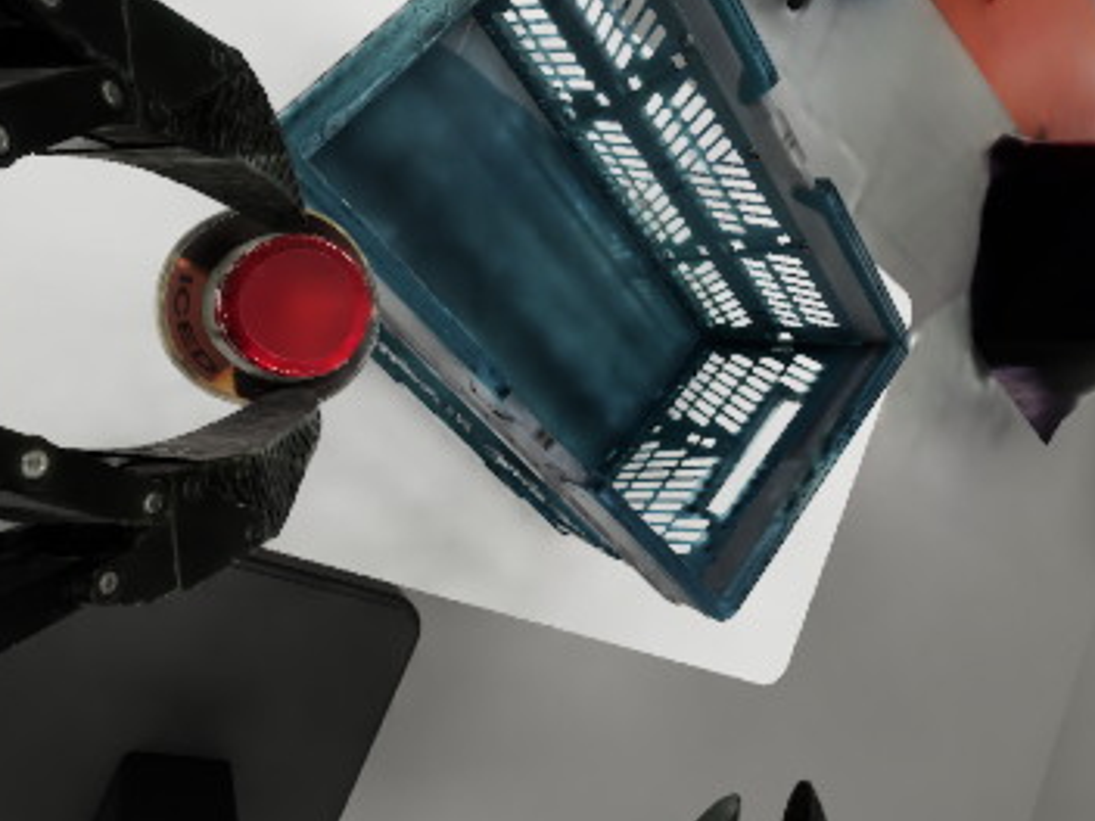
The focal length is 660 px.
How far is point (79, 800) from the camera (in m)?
0.906
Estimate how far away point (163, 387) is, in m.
0.502
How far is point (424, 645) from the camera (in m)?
1.481
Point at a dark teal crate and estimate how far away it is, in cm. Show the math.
Location: (384, 144)
Edge pixels: (382, 369), (805, 154)
Size in pixels = sqrt((805 - 382)**2 + (369 - 154)**2) = 475 px
True size ~ 37.7 cm
Distance from the camera = focal length * true size / size in pixels = 660 * 37.7 / 475 = 52.4 cm
